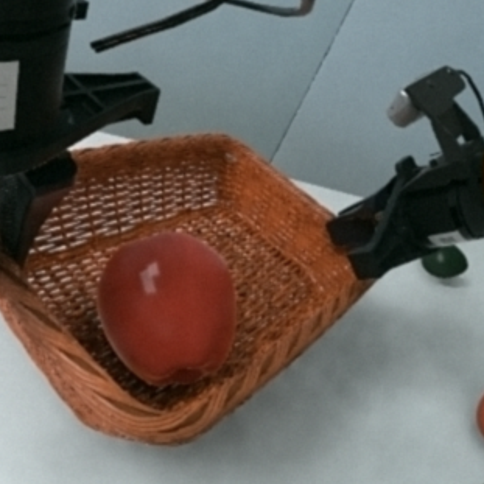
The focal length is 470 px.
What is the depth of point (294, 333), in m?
0.246
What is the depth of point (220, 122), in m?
0.730
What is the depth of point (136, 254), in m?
0.234
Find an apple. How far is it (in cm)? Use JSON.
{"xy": [179, 308], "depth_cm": 21.9}
